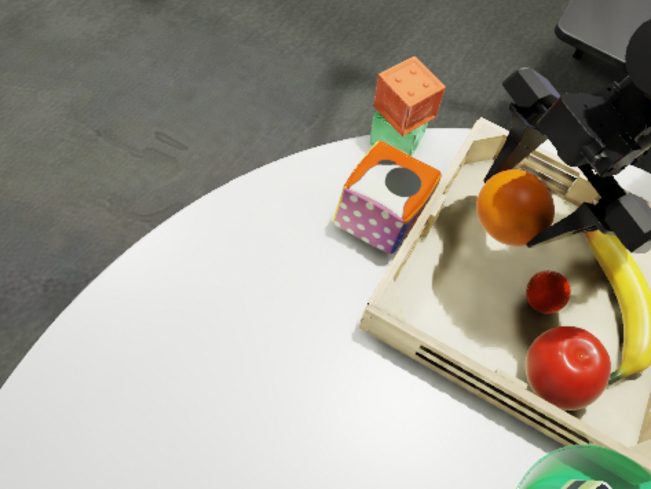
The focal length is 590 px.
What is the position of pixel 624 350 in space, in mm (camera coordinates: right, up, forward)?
(306, -109, 586)

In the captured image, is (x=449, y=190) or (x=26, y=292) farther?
(x=26, y=292)

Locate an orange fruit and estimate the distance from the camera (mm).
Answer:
[516, 199], 496 mm

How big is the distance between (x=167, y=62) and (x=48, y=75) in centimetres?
30.6

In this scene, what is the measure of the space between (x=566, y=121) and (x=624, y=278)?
0.271 m

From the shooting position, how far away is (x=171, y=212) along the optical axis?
4.941 feet

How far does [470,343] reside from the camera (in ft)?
1.971

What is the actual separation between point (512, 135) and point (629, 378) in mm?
288

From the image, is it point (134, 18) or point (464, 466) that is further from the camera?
point (134, 18)

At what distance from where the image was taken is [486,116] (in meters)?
1.697

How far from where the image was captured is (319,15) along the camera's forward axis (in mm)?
1848

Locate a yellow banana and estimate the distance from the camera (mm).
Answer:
(642, 331), 578 mm

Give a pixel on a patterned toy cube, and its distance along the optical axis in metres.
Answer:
(370,190), 0.588 metres

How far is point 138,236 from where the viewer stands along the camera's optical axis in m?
1.474

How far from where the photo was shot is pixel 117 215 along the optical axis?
58.93 inches

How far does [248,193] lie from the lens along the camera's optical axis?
67.4 cm

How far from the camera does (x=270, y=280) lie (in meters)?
0.628

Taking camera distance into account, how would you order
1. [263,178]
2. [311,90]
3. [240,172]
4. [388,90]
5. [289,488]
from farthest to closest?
[311,90], [240,172], [263,178], [388,90], [289,488]

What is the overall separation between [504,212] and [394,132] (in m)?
0.220

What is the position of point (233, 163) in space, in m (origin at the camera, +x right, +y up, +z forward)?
(-0.238, 0.216, 1.580)
